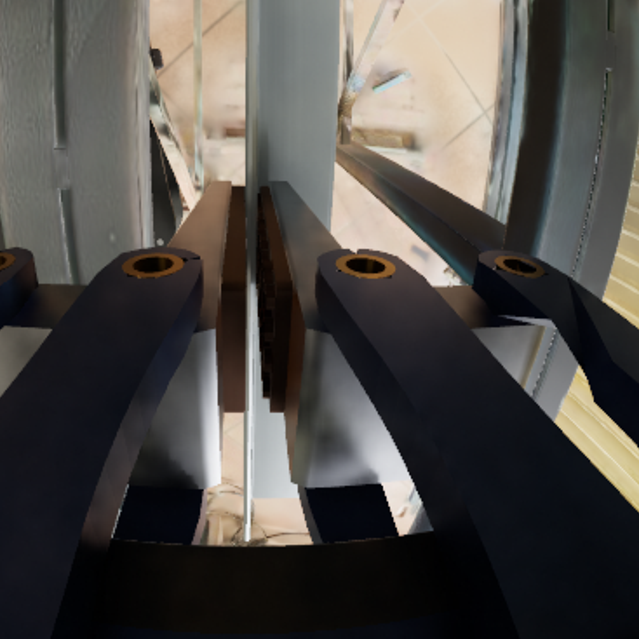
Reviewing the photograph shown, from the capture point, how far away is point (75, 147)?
0.15 m

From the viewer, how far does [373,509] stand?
5.0cm

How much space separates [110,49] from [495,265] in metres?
0.16

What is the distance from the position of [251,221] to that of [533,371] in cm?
21.8

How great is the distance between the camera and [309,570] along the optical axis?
2.1 cm

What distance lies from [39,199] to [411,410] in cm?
18.8

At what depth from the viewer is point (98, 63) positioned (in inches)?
5.38

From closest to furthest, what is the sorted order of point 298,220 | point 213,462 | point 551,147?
point 213,462
point 298,220
point 551,147

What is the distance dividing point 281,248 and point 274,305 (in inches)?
0.45

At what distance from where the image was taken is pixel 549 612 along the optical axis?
14 mm

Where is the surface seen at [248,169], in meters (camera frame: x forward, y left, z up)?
(0.081, 0.013, 0.029)

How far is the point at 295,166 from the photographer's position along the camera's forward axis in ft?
0.33

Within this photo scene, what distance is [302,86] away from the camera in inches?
3.61

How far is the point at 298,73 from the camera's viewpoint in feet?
0.29

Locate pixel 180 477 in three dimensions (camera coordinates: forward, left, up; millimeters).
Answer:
(48, 15, -19)

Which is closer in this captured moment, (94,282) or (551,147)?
(94,282)
